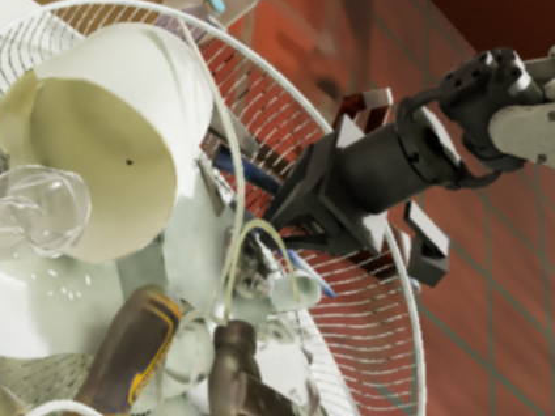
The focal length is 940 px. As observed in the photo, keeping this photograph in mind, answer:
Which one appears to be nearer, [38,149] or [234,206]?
[38,149]

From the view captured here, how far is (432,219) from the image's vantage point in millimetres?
2683

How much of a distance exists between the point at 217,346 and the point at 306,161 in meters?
0.18

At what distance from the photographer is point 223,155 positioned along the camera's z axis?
2.476ft

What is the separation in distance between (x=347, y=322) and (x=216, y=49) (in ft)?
2.32

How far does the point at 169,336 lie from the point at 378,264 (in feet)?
5.73

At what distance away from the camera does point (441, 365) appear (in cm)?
237.2

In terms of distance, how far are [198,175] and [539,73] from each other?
26.2 centimetres

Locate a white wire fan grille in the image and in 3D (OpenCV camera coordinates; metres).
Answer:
(216, 26), at (-0.048, -0.143, 0.745)

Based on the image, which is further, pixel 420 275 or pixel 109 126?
pixel 420 275

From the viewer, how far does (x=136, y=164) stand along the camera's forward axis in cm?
67.2

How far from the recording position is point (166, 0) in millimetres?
1780

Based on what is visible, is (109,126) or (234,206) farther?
(234,206)

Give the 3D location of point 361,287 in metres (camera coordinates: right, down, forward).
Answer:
(0.201, 0.189, 2.249)

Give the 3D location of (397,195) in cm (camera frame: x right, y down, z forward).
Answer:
(8.7, -0.9, 68.2)

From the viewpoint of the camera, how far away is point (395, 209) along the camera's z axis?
2542 millimetres

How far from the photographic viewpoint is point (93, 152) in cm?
66.4

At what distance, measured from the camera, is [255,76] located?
7.536 feet
